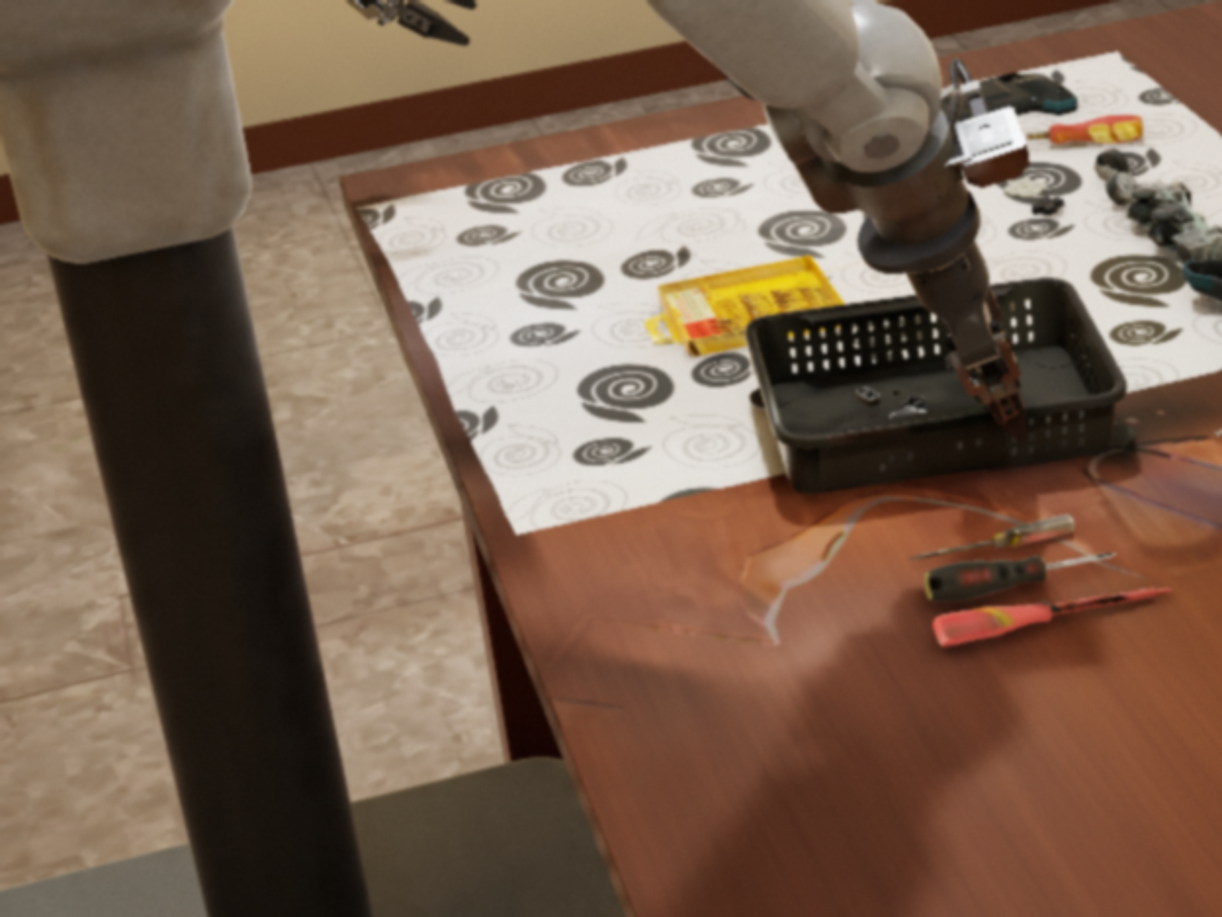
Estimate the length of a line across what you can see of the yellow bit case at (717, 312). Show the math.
True span ≈ 15.1 cm
Opposite edges: (645, 327), (834, 289)
Span in pixels = sqrt((834 - 645)^2 + (327 - 289)^2) = 193 px
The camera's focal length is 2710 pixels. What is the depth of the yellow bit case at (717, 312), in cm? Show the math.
Distance = focal length * true span / span in pixels = 2710 * 15.1 / 193 = 212.0 cm
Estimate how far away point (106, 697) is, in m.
3.19
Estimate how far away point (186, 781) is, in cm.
208.2
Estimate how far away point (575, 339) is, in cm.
211.0
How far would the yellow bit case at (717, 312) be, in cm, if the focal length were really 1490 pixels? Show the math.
Distance = focal length * true span / span in pixels = 1490 * 15.1 / 193 = 116.6 cm
